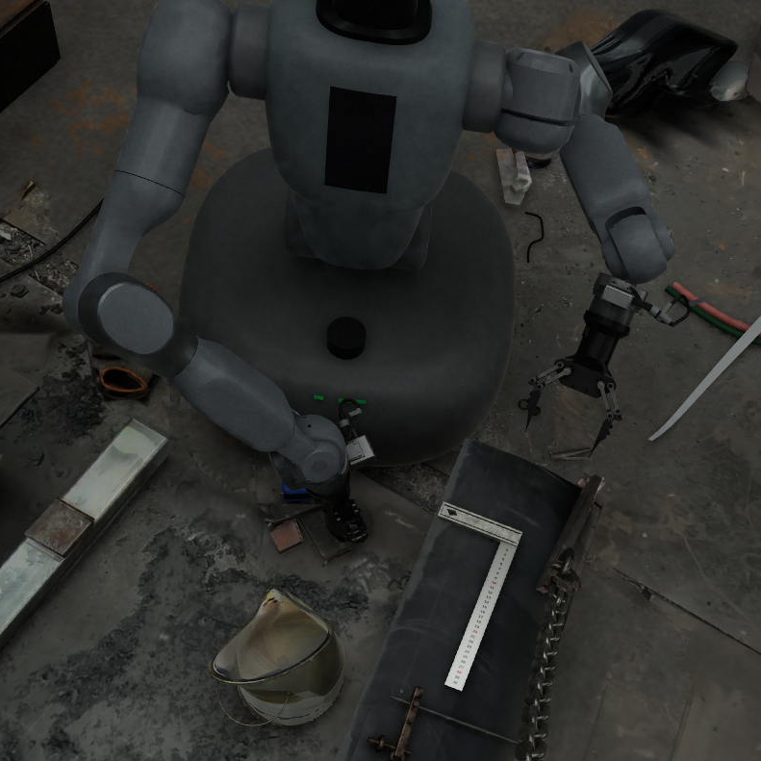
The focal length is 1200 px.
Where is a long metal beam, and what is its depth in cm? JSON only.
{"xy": [118, 467], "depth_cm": 192.6}
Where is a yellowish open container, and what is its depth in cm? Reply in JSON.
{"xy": [296, 646], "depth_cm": 183.8}
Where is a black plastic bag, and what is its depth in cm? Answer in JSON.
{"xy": [672, 41], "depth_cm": 252.3}
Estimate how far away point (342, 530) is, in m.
1.984
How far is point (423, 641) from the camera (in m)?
1.660
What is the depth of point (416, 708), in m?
1.595
